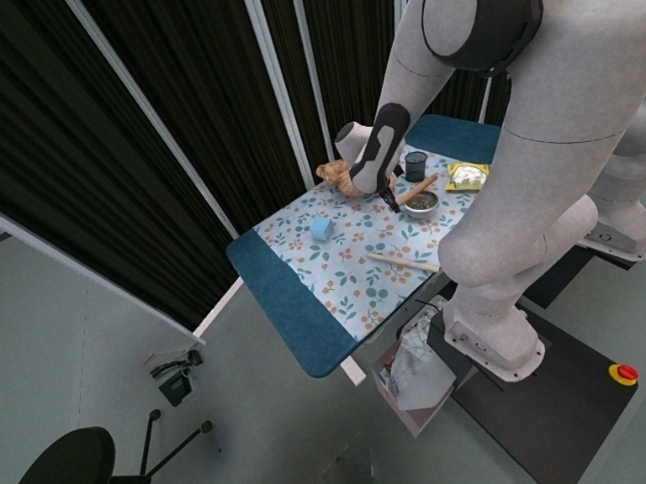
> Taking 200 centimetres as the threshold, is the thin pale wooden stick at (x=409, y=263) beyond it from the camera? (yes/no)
No
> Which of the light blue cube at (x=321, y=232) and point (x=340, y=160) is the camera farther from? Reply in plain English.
Looking at the light blue cube at (x=321, y=232) and point (x=340, y=160), the one further back is point (x=340, y=160).
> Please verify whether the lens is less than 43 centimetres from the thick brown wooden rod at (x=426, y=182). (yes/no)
No
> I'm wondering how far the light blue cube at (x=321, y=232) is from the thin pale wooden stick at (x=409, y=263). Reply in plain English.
The distance of the thin pale wooden stick at (x=409, y=263) from the light blue cube at (x=321, y=232) is about 34.0 centimetres.
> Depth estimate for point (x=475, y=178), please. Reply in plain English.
The distance from the camera to point (x=475, y=178) is 95.9 centimetres.
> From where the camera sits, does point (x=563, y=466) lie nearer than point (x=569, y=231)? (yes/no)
No
